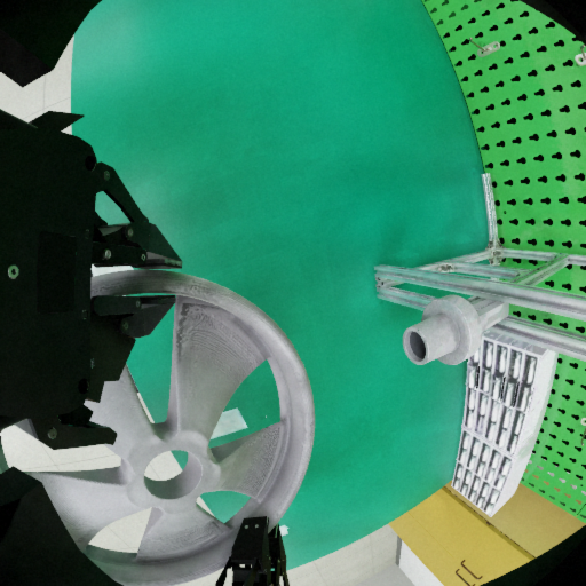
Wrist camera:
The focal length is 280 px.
Looking at this photo, is the stand seen at (450, 333) farther from the camera than point (444, 77)? (yes/no)

No

I need to know: is point (449, 211) over 100cm from the camera? (yes/no)

No

Camera distance of point (425, 386)?

In this image, the depth of point (425, 386) is roughly 60.4cm.

Let me check the distance from the stand seen at (450, 333) to point (553, 229).

Taking depth into account, the stand seen at (450, 333) and point (553, 229) are 54.3cm apart.

Tell me the distance from the viewpoint to point (405, 490).

The depth of point (405, 490) is 67.3cm.

How far does the camera sit from point (519, 460)?

The z-distance from the camera to point (519, 460) is 51.7cm.

Depth reading at point (140, 100)?

Point (140, 100) is at a depth of 32.4cm.

How far does the camera sit from point (553, 229)?

Along the camera's viewing axis, point (553, 229) is 45.2cm out.

